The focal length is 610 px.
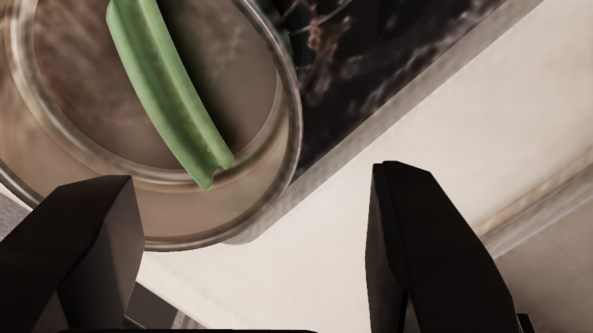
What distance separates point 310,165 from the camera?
0.654ft

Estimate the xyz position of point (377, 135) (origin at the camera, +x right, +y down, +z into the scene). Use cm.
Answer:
(2.5, -1.0, 19.0)

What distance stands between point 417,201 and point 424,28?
0.08 meters

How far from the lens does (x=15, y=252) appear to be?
0.10 m

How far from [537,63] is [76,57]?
13.7cm

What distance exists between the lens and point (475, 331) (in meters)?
0.08

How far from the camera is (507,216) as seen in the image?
0.661ft

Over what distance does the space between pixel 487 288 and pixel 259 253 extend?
0.485 feet

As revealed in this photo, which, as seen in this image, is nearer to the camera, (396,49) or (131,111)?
(396,49)

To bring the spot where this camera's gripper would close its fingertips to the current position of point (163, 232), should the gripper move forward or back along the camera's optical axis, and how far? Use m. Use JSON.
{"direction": "forward", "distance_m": 0.061}

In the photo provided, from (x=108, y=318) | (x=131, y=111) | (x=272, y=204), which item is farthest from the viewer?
(x=131, y=111)

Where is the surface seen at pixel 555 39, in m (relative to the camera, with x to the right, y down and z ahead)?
(0.072, -0.035, 0.170)

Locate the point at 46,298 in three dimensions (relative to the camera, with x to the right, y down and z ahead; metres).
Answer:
(-0.036, 0.019, 0.088)

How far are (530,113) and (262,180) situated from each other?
83 mm

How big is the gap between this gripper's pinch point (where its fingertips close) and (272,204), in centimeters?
4.3

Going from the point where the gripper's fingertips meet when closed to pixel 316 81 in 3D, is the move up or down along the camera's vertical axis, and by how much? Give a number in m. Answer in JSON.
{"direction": "up", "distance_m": 0.036}

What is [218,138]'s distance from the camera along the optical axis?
18.6cm

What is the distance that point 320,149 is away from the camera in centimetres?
19.5

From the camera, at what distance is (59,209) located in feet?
0.36

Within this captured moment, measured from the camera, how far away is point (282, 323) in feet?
0.82

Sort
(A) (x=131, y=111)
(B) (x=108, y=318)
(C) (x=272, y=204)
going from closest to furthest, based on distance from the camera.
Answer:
(B) (x=108, y=318), (C) (x=272, y=204), (A) (x=131, y=111)

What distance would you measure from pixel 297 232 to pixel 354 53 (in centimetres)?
7.5

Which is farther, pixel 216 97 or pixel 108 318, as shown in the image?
pixel 216 97

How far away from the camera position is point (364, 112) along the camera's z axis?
186mm

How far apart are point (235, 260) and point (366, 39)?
0.341 feet

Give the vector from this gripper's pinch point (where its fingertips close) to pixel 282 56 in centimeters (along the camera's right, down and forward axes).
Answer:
(0.6, -3.6, 1.7)
